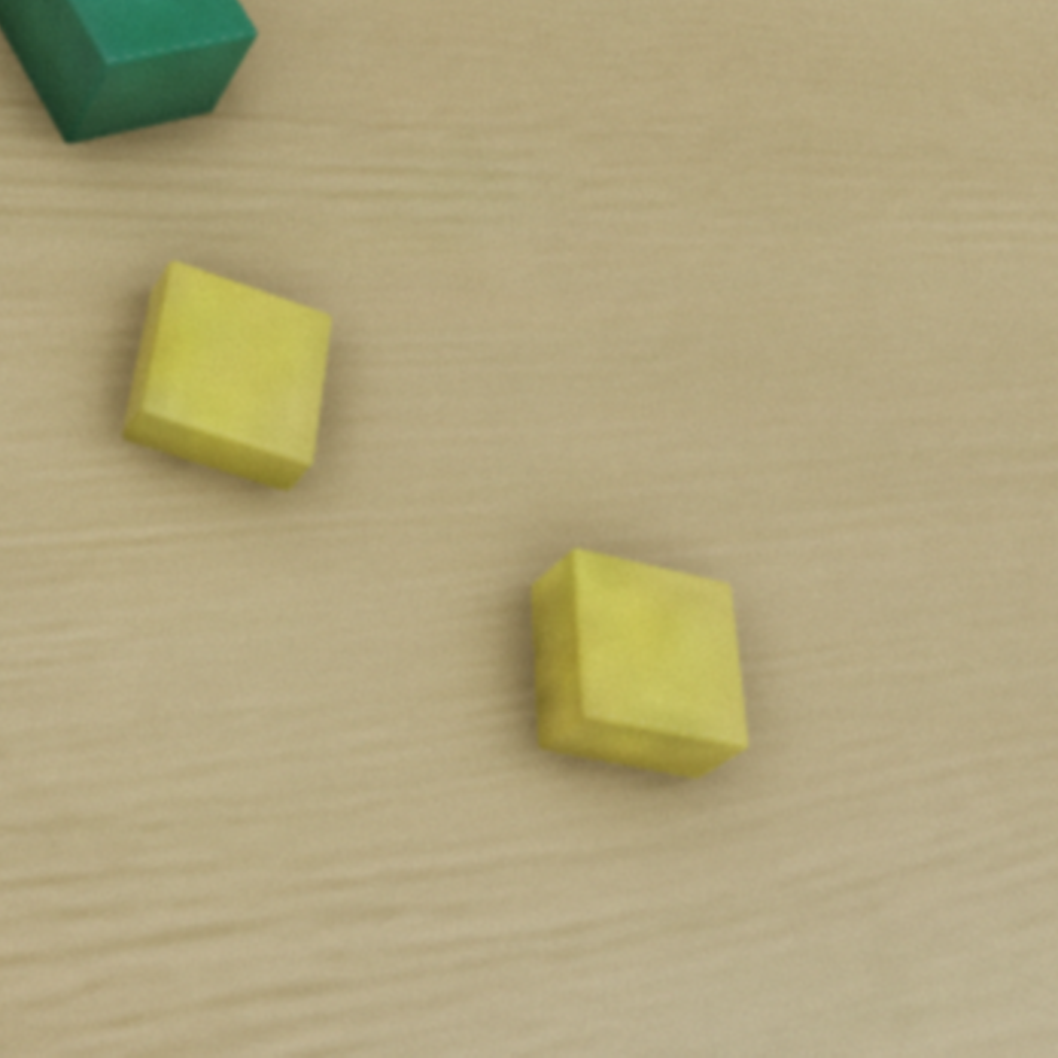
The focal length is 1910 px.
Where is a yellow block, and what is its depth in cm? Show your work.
Location: (664, 630)
Edge pixels: (639, 563), (639, 769)
Apparent size = 769 − 563 = 206 px
Physical size ≈ 3.5 cm
Distance from the camera = focal length × physical size / apparent size = 1910 × 3.5 / 206 = 32.5 cm
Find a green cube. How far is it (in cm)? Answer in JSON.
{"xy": [138, 31], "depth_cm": 33.5}
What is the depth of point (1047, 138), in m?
0.486
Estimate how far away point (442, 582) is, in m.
0.332
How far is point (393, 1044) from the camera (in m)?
0.284
